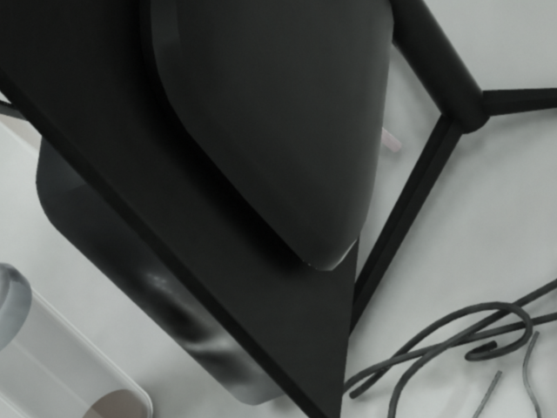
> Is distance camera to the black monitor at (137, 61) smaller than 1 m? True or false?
False.
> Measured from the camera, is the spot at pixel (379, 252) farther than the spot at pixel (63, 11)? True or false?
True.
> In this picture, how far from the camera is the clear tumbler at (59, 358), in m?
About 1.76 m.
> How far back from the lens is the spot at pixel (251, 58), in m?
About 1.50 m.
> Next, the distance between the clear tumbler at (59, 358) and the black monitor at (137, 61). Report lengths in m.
About 0.36 m.
